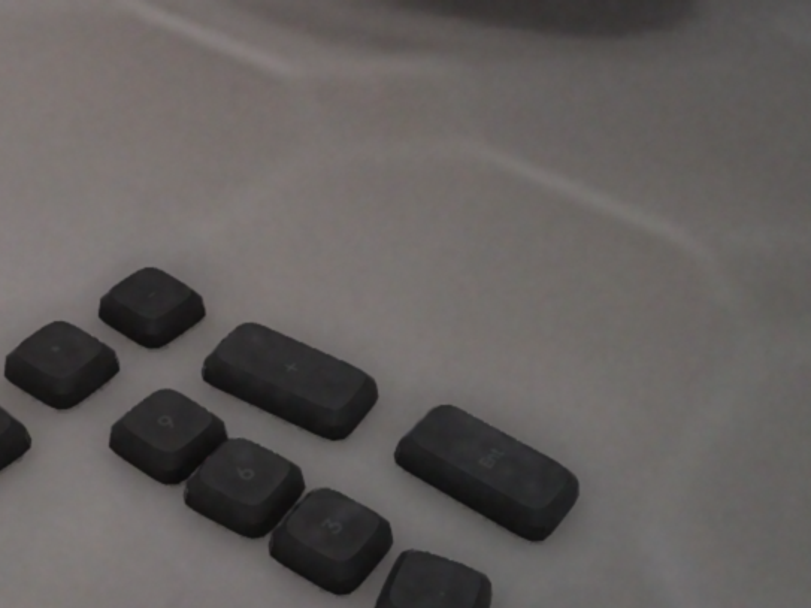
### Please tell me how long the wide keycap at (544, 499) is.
The true length of the wide keycap at (544, 499), not its pixel size, is 3.5 centimetres.

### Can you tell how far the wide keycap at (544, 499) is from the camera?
The depth of the wide keycap at (544, 499) is 23.0 centimetres.

